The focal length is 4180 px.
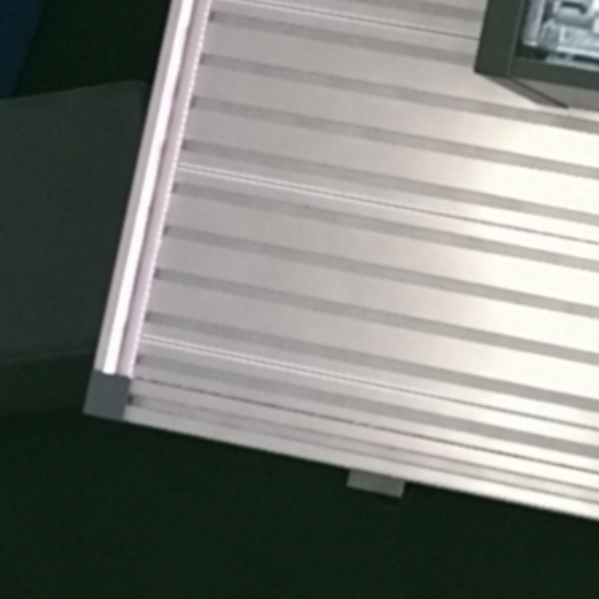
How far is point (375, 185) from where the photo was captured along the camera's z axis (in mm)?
3758

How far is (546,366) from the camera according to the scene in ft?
12.076

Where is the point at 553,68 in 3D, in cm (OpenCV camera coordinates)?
(21.4, -19.5, 352.7)

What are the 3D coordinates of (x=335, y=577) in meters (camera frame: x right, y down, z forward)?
(0.040, 0.307, 4.620)

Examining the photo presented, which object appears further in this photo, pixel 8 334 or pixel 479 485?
pixel 8 334

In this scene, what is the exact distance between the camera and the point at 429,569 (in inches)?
180.28

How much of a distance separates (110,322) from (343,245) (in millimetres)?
236

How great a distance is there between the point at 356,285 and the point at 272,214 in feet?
0.347

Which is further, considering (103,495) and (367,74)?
(103,495)

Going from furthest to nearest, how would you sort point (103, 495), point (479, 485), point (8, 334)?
point (103, 495), point (8, 334), point (479, 485)

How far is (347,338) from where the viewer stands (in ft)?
12.308

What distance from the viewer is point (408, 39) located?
12.345ft

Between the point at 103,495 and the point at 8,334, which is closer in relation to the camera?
the point at 8,334

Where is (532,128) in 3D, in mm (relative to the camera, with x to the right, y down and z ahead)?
(207, -152, 3710)

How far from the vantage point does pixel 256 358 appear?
3781 mm

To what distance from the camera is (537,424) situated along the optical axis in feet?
12.067

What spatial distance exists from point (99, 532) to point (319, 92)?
3.533ft

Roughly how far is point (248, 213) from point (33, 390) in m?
0.831

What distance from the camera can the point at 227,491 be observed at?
184.28 inches

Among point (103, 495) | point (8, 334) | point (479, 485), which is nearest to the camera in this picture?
point (479, 485)

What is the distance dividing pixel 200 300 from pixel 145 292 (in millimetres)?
55

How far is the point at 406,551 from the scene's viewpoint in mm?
4591

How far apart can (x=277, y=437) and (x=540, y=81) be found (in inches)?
17.63
